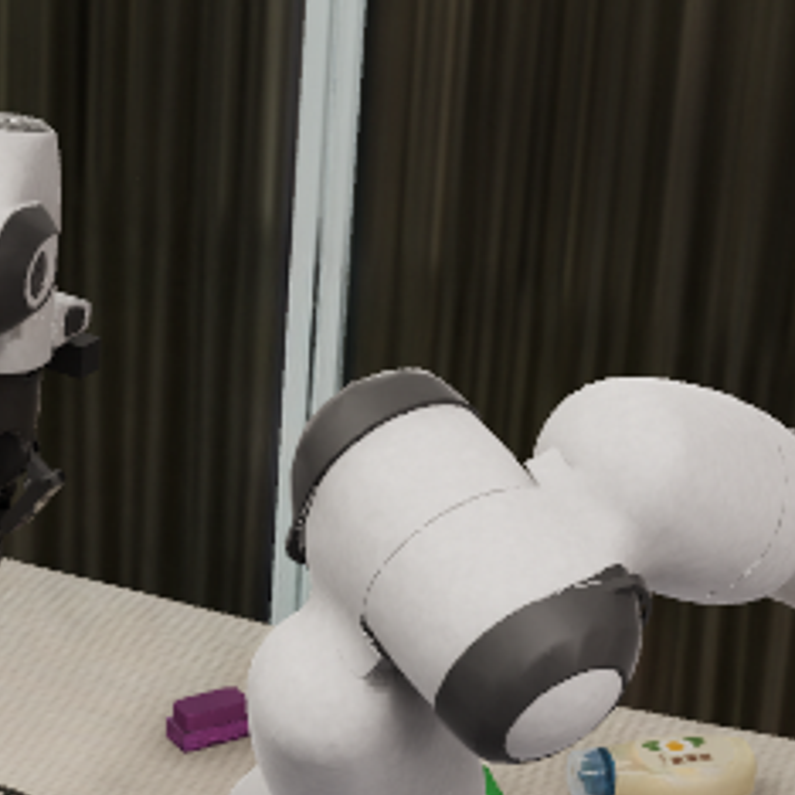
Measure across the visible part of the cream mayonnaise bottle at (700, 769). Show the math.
Physical span ≈ 12.6 cm
Edge pixels: (604, 769), (757, 769)
Apparent span = 757 - 604 = 153 px
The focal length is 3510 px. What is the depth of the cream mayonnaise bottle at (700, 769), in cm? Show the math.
Depth = focal length * physical span / apparent span = 3510 * 12.6 / 153 = 289.1 cm
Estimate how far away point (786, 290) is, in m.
3.05
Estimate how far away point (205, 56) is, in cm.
309.7
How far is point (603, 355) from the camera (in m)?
3.13
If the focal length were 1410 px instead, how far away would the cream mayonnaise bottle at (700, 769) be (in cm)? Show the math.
Depth = focal length * physical span / apparent span = 1410 * 12.6 / 153 = 116.1 cm
